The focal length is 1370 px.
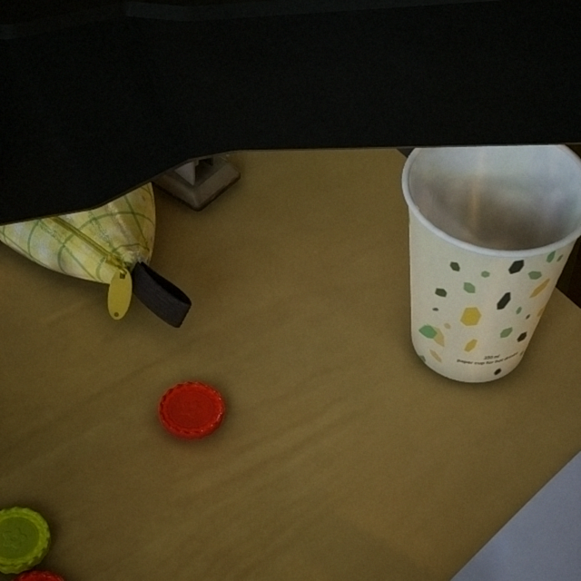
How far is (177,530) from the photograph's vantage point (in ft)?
2.065

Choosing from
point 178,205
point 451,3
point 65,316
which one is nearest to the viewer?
point 451,3

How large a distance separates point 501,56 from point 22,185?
10.7 cm

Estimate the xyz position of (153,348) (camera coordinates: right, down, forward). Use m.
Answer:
(-0.070, 0.029, 0.702)

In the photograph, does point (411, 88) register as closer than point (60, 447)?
Yes

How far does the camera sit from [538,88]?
0.803ft

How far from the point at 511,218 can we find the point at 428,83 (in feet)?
1.470

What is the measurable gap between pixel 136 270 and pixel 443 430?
0.172m

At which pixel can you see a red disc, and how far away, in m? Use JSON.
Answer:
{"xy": [189, 412], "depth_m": 0.669}

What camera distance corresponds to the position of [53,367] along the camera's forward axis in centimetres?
69.1

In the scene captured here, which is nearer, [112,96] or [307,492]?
[112,96]

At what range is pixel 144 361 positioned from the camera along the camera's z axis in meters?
0.696

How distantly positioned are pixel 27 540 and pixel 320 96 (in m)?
0.404

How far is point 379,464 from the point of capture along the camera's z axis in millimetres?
659

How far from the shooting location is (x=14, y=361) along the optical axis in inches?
27.25

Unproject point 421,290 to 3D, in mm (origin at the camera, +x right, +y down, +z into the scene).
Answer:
(63, 0, 659)

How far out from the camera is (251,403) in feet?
2.233

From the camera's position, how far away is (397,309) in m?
0.727
